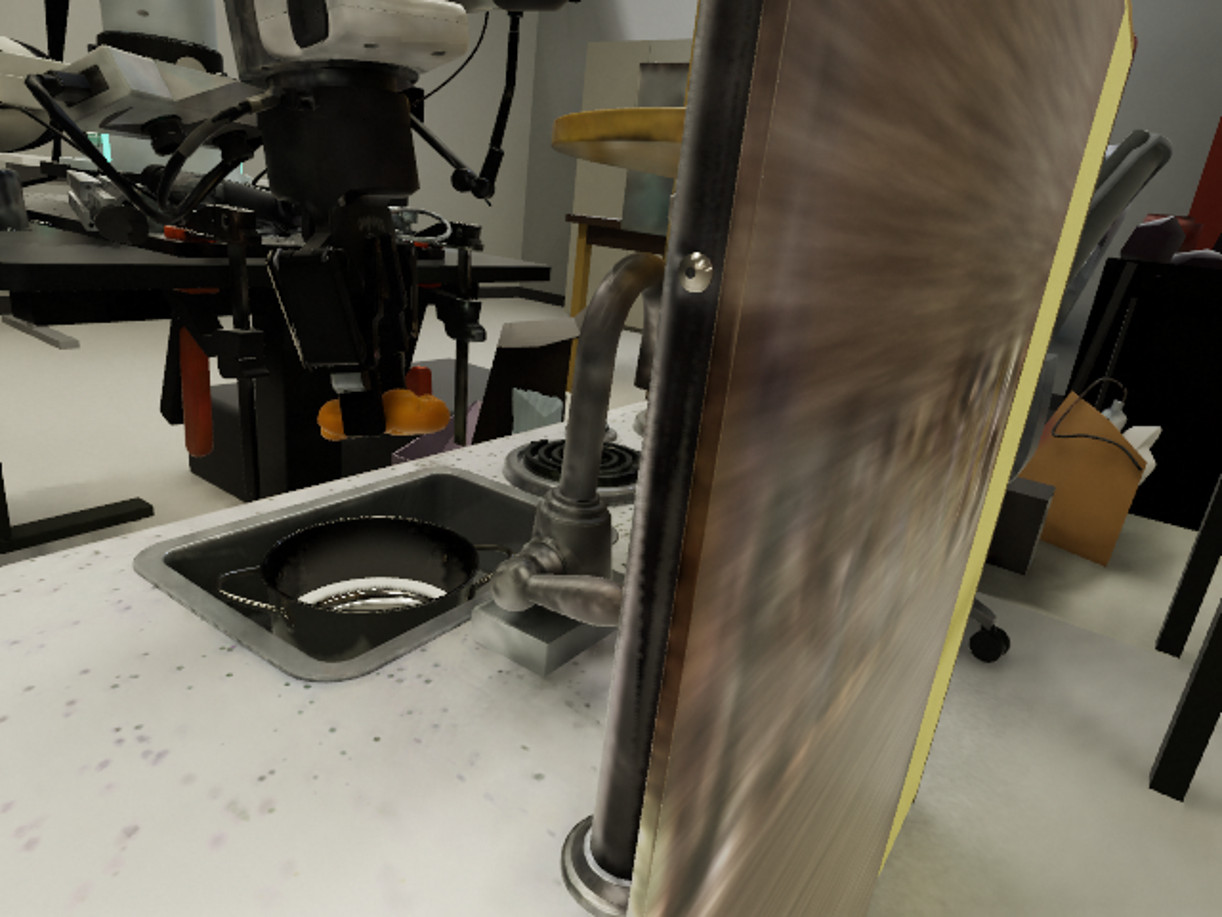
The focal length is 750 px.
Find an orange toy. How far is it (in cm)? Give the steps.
Position in the image: (403, 421)
Edge pixels: (384, 412), (450, 412)
Apparent size = 450 - 384 = 66 px
Physical size ~ 3.6 cm
Depth = focal length * physical size / apparent size = 750 * 3.6 / 66 = 40.9 cm
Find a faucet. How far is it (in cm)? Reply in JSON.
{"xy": [581, 421], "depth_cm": 36.4}
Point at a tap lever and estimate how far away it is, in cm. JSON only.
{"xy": [508, 577], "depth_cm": 34.8}
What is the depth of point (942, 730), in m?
1.29
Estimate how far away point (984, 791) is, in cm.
115.6
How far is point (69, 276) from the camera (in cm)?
52.8
